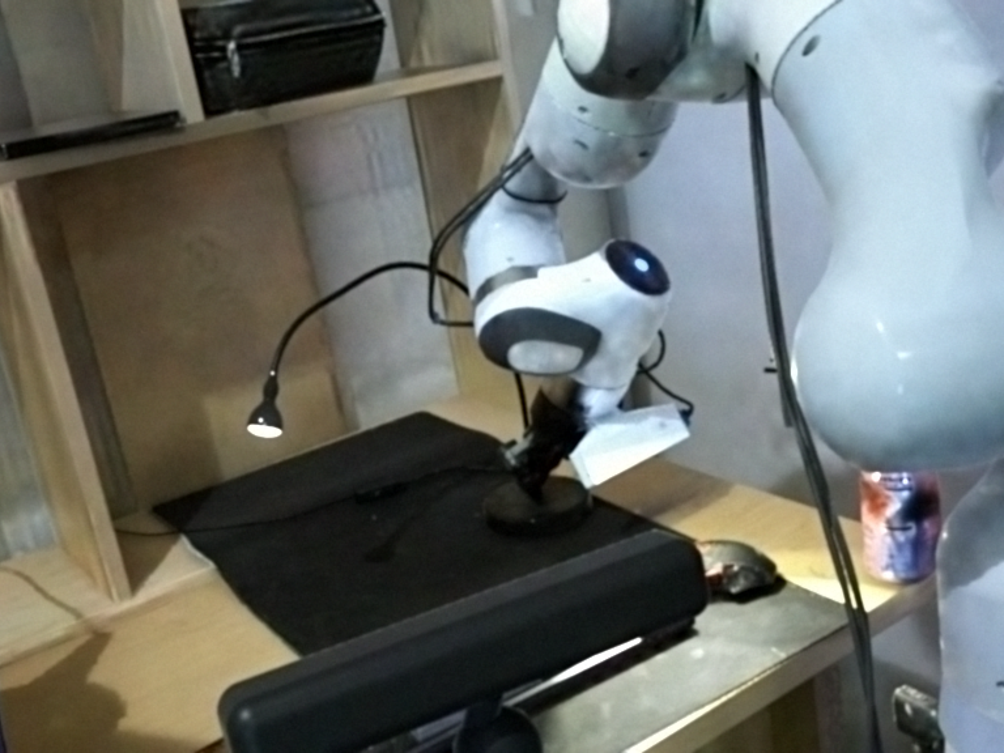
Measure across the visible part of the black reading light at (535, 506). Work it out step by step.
True size ≈ 11.9 cm
Edge pixels: (485, 517), (590, 496)
Size in pixels = √((590 − 485)² + (517 − 496)²) = 107 px
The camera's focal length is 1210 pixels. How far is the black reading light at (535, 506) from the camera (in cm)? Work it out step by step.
Depth = focal length × true size / size in pixels = 1210 × 11.9 / 107 = 134.6 cm
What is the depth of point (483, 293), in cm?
111.5
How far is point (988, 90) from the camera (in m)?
0.604
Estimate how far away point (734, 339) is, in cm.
180.0
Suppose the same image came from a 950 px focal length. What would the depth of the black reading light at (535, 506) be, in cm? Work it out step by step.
Depth = focal length × true size / size in pixels = 950 × 11.9 / 107 = 105.7 cm
